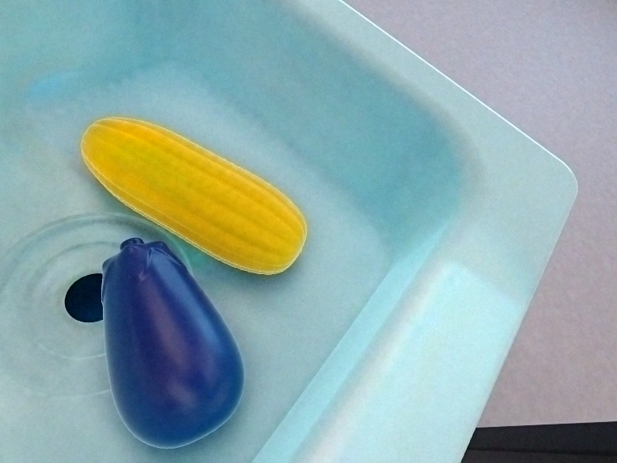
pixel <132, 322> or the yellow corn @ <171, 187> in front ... pixel <132, 322>
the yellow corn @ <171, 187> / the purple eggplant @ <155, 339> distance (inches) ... 2.0
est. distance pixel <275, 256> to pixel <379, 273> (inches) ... 2.1
